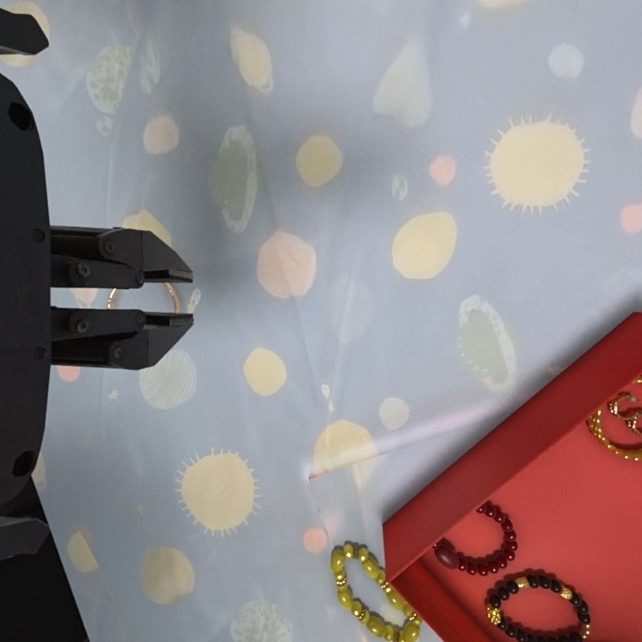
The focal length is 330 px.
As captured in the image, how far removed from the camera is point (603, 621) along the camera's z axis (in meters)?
0.24

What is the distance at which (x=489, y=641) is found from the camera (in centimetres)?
24.6

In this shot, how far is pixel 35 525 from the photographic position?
86 mm

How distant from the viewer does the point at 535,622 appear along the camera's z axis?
9.66 inches

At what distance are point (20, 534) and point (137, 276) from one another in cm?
7.6

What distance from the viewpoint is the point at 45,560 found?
0.40 metres

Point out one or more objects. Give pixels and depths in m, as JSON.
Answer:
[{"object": "yellow-green bead bracelet", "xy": [409, 636], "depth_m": 0.248}, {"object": "red bead bracelet", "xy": [447, 552], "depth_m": 0.238}]

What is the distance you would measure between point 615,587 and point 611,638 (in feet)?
0.13

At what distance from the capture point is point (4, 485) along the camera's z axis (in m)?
0.06

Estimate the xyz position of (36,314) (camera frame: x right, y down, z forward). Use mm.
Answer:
(-54, -1, 62)

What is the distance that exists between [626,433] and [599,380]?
0.228 ft

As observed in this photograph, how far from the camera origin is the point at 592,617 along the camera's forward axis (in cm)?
24.1

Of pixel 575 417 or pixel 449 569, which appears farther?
pixel 449 569

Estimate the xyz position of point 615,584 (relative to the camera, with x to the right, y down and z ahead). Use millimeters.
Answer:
(213, 189, 238)

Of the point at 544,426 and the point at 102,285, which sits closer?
the point at 102,285

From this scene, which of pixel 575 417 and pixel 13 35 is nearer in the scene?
pixel 13 35

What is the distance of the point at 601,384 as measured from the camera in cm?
19.5
